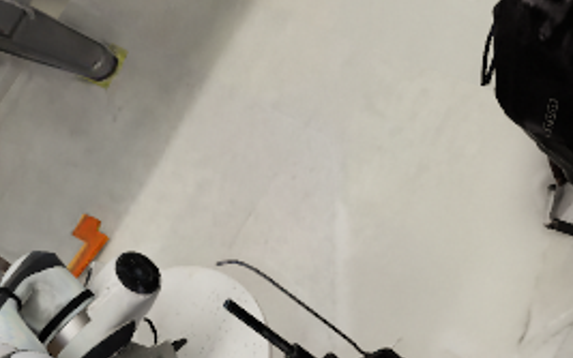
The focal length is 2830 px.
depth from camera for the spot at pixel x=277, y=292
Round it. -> 4.9 metres.
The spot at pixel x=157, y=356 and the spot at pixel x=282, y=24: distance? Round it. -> 1.4 metres.
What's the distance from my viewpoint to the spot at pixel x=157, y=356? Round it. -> 4.0 metres.
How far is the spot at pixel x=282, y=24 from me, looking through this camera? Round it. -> 5.2 metres.
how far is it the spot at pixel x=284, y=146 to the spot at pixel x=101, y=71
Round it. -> 0.5 metres.
